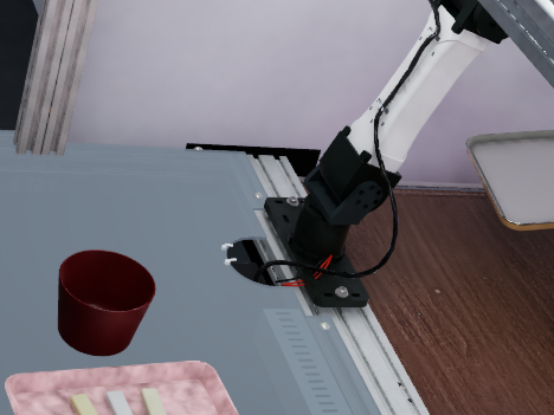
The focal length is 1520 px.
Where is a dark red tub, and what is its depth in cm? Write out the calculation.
Location: (120, 283)
Edges: (107, 250), (107, 355)
Size in the image = 355 - 250 = 105 px
Actual size ~ 11.4 cm
Distance = focal length * actual size / size in the image = 1520 * 11.4 / 105 = 165.0 cm
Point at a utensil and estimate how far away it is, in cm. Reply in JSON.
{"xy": [150, 399], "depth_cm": 153.8}
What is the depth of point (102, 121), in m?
1.936
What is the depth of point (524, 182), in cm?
192.8
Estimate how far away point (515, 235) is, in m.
2.001
